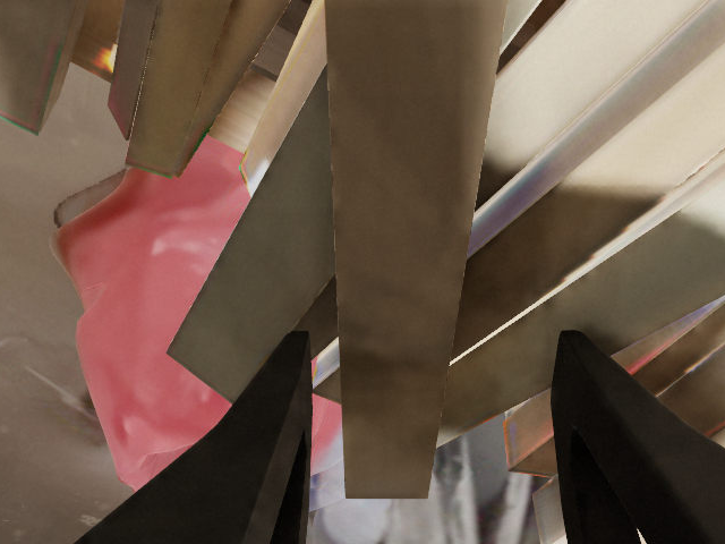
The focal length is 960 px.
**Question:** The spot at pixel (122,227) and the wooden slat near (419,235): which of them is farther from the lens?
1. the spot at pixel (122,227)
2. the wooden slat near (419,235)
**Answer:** 1. the spot at pixel (122,227)

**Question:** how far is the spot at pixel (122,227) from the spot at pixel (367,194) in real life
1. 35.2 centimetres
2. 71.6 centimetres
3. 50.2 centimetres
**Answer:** 2. 71.6 centimetres

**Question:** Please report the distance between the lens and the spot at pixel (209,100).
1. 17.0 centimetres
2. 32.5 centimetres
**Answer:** 1. 17.0 centimetres

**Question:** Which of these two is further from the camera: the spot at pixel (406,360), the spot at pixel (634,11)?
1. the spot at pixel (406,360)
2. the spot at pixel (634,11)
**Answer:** 1. the spot at pixel (406,360)

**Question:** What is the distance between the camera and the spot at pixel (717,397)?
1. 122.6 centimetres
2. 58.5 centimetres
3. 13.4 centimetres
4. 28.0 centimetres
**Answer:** 3. 13.4 centimetres

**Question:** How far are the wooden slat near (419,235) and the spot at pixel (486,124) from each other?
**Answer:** 2.0 centimetres

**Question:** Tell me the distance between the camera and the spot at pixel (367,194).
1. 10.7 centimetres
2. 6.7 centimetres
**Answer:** 1. 10.7 centimetres

